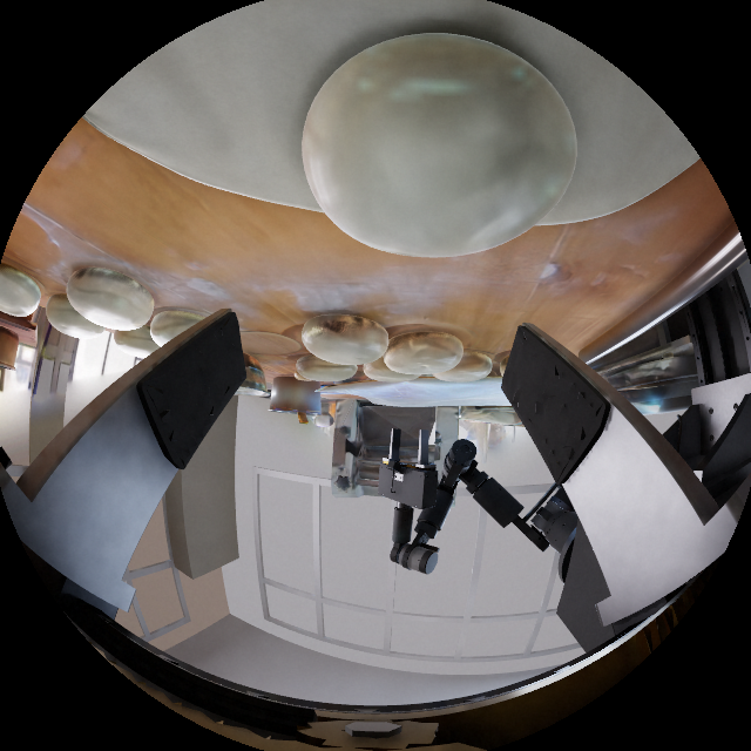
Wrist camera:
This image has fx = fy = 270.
- offset fingertips→the spot at pixel 536,175, gripper frame, all three axes
(Unit: centimetres) Leave out the unit. Positive means right and down and forward.
= 5.0, -5.9, 0.8
- Depth estimate for the metal rolling pin at pixel 614,338, please. (Unit: centimetres) Leave out the unit.
= 21.9
- After going 2 centimeters forward, am I still short of the spot at pixel 374,232? Reply YES or NO.
= YES
- Lateral shift needed to align the end effector with the metal rolling pin at pixel 614,338? (Unit: centimetres) Leave out the unit. Use signs: + is right.
= 26.9
- Compute the lateral displacement of the spot at pixel 311,215 from the center of the fingertips. (Unit: centimetres) Leave out the unit. Use signs: + is right.
= -3.6
